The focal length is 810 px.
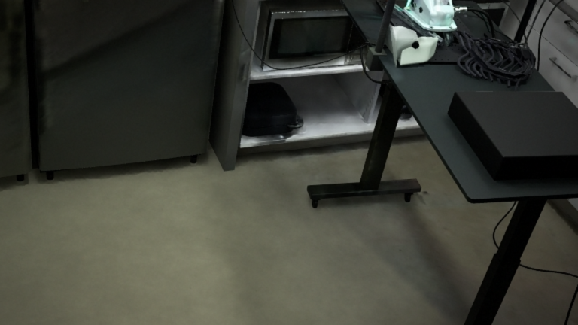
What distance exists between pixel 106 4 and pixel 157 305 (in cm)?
115.7

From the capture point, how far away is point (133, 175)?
3638 mm

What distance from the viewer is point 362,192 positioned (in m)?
3.667

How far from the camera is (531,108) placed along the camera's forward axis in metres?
2.523

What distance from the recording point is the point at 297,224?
3548mm

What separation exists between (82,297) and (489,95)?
165.4cm

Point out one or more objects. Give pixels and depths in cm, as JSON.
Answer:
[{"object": "white curved shell", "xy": [420, 47], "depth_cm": 278.3}]

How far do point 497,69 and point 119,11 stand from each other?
1430 millimetres

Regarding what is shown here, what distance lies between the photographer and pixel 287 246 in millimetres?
3429

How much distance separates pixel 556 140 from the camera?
2.399 m

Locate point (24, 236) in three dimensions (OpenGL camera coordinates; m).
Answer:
(-1.059, -0.297, -3.236)

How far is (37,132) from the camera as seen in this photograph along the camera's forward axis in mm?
3372

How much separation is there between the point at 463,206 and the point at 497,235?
0.223 m

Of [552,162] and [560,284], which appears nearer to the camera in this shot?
[552,162]

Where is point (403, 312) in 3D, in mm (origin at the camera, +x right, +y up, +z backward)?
(459, -600, -3229)

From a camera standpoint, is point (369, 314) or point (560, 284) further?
point (560, 284)

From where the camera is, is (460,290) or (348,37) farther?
(348,37)

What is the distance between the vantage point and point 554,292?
346.0 cm
